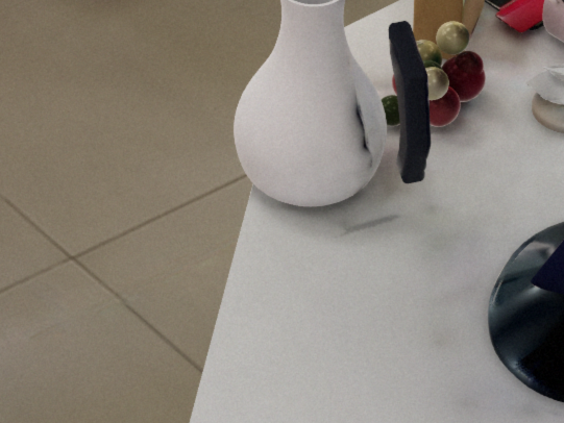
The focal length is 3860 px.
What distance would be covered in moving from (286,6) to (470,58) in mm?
257

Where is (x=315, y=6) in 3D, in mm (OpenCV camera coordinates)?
(28, -171, 3217)

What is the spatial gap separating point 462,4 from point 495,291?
33.5 centimetres

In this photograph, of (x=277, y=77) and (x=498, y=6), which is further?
(x=498, y=6)

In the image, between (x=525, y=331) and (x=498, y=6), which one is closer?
(x=525, y=331)

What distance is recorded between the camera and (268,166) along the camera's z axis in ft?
10.80

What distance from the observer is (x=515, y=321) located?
126.23 inches

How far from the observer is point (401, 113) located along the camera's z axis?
10.758 ft

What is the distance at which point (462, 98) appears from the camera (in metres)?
3.44

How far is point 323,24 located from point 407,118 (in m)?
0.11

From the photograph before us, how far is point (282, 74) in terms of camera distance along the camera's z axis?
10.724ft

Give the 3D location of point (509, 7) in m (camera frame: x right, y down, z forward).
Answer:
(0.209, -0.188, 3.554)

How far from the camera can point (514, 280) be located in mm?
3247

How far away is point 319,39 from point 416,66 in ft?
0.28

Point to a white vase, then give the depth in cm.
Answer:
(315, 120), 326.7 cm

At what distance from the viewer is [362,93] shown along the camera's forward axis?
3.29 metres

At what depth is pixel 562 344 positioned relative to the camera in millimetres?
3180
